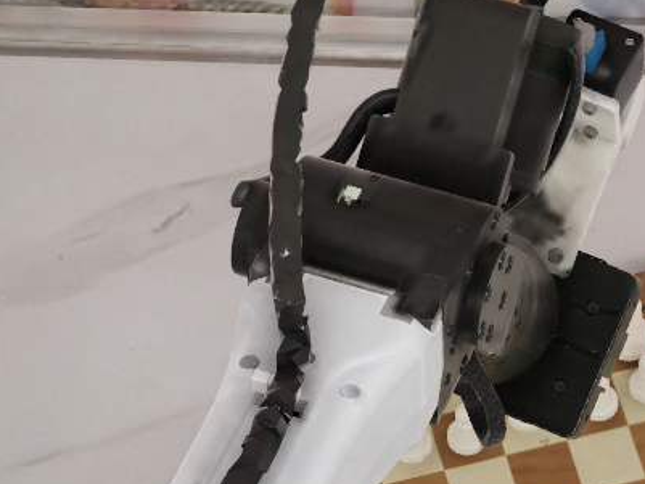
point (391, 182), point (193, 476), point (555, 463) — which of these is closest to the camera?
point (193, 476)

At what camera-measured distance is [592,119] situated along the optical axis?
1437 mm

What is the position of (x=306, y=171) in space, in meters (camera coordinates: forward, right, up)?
(1.276, -0.005, 0.023)

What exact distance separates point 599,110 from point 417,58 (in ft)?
0.42

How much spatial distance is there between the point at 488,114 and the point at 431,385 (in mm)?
113

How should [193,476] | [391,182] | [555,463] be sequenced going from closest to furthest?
[193,476]
[391,182]
[555,463]

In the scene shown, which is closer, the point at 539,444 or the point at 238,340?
the point at 238,340

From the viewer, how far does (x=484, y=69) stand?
1317 mm

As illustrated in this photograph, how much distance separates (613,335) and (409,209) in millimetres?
179

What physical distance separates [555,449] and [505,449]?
20mm

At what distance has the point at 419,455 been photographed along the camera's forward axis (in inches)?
61.88

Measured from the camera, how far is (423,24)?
1323 mm

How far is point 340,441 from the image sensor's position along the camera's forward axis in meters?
1.20

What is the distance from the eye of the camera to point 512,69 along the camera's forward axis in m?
1.31

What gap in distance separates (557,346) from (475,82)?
0.477ft

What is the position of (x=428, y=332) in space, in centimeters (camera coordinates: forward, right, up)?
(123.3, 3.3, -2.8)

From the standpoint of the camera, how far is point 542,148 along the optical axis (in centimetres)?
134.7

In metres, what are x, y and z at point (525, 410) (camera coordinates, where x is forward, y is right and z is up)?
(1.426, 0.073, -0.061)

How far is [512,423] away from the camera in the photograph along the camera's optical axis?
157.9cm

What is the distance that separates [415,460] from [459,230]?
32.9 centimetres

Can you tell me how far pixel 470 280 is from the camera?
1.26 meters

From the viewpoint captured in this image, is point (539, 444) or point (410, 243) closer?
point (410, 243)

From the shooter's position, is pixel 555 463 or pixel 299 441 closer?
pixel 299 441
